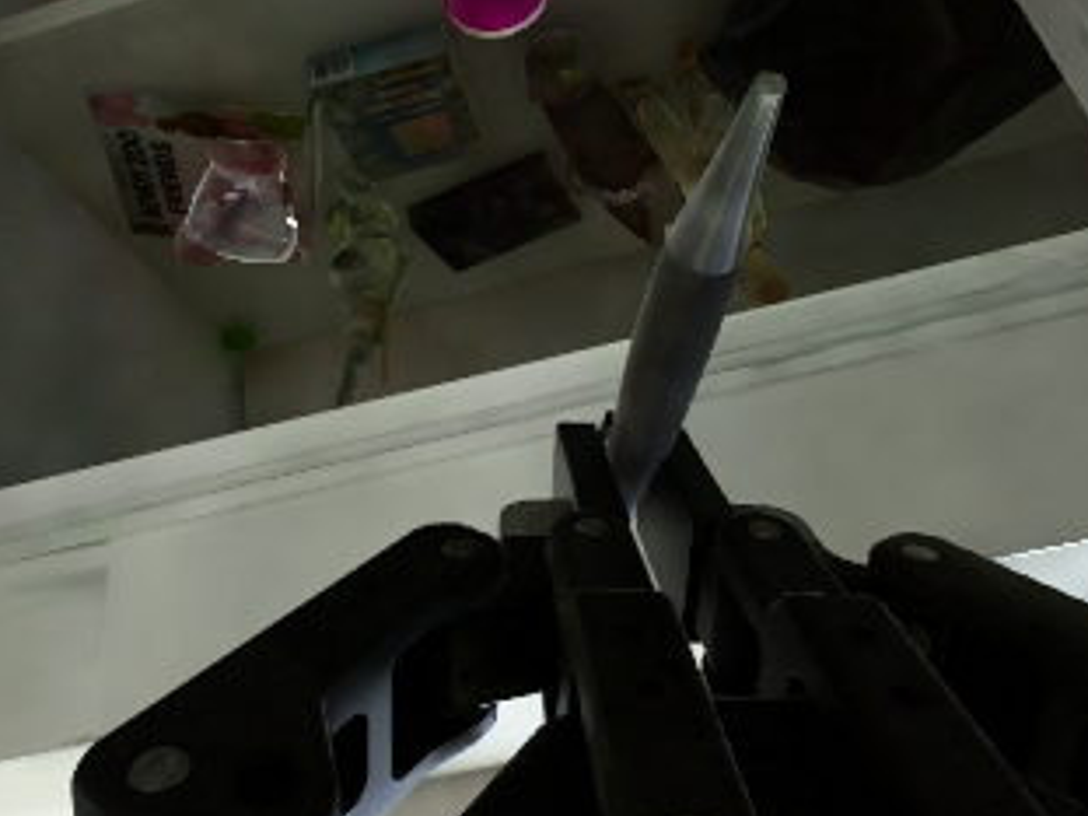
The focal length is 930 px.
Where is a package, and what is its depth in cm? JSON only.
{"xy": [169, 183], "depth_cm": 63.8}
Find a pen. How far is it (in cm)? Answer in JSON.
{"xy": [697, 285], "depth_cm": 10.7}
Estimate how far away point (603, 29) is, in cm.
58.8
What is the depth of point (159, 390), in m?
0.703
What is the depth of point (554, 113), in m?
0.592
